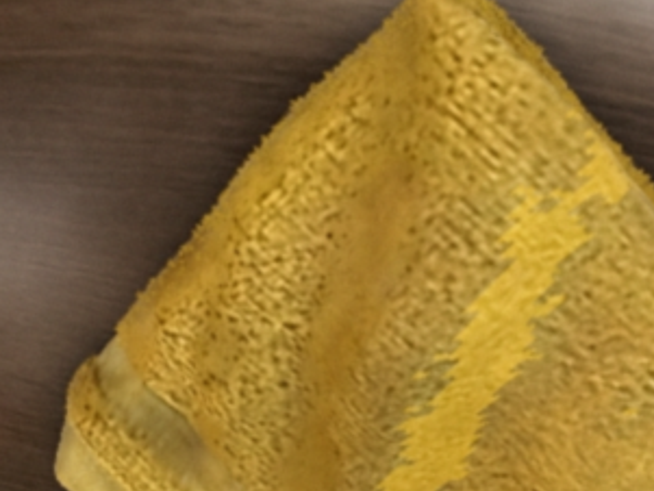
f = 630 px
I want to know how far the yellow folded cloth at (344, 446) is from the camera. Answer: Approximately 14.1 cm.
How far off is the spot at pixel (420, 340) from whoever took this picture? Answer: Depth: 12.3 cm.
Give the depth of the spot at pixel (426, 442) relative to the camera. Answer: 13.8 cm, roughly.
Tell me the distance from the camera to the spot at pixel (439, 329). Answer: 12.1 cm from the camera.
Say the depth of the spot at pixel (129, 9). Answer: Maybe 15.6 cm.
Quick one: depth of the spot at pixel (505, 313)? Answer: It's 12.3 cm away.
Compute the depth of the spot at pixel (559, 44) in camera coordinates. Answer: The camera is 13.8 cm from the spot at pixel (559, 44).
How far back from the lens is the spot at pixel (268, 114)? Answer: Roughly 15.5 cm.
